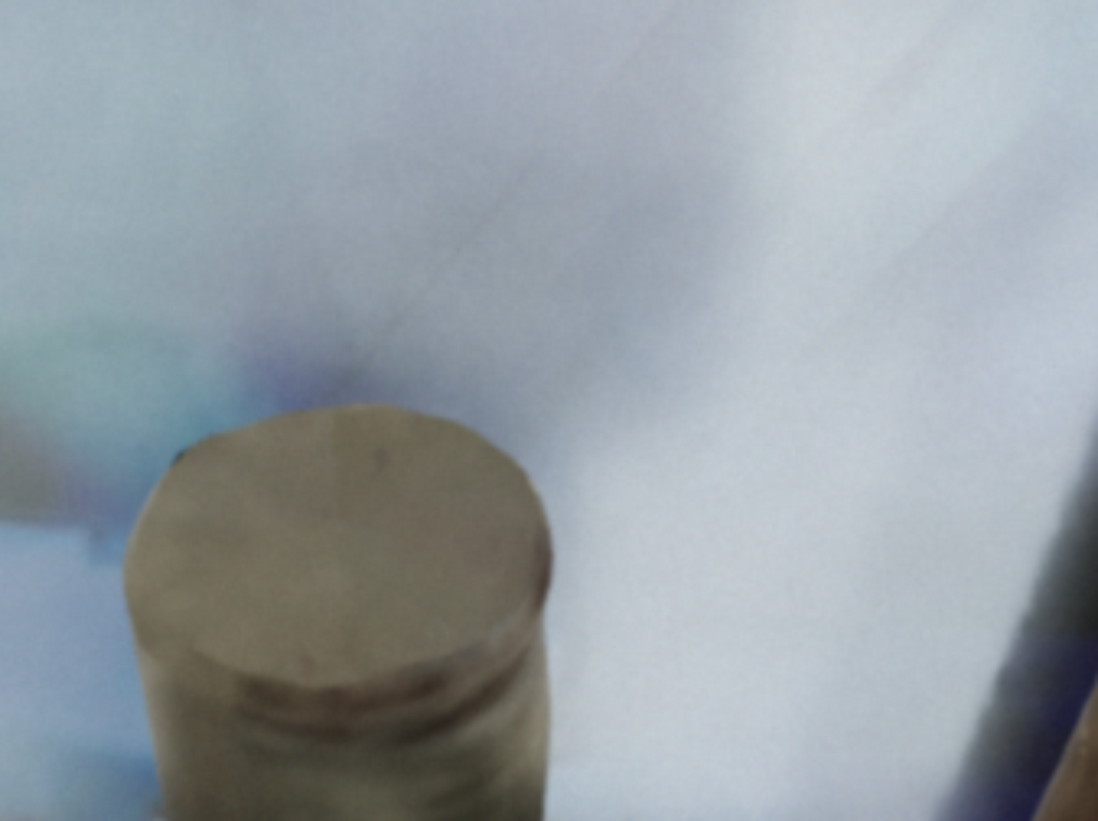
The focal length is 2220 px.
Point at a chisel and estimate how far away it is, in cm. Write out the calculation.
Location: (268, 555)
Edge pixels: (144, 697), (549, 697)
Size in pixels = 549 - 144 = 405 px
Physical size ~ 2.9 cm
Depth = focal length * physical size / size in pixels = 2220 * 2.9 / 405 = 15.9 cm
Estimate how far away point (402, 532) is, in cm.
15.4
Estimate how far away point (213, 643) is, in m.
0.147
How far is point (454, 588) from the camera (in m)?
0.151
